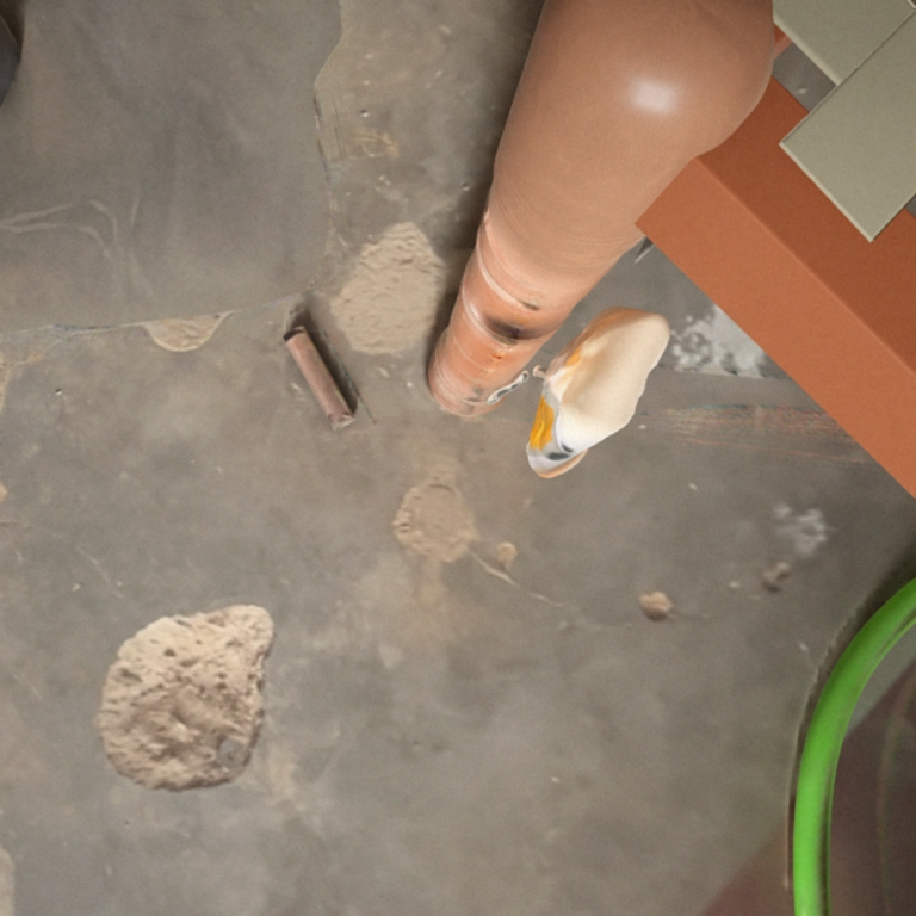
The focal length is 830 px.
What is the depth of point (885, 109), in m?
0.30
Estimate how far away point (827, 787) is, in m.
0.81
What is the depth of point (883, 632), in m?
0.85
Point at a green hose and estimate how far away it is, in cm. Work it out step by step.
Location: (810, 868)
Endpoints: (794, 909), (881, 607)
Apparent size = √((881 − 794)² + (909 − 607)²) = 314 px
Actual size ≈ 30.9 cm
Distance = focal length × actual size ÷ apparent size = 830 × 30.9 ÷ 314 = 81.7 cm
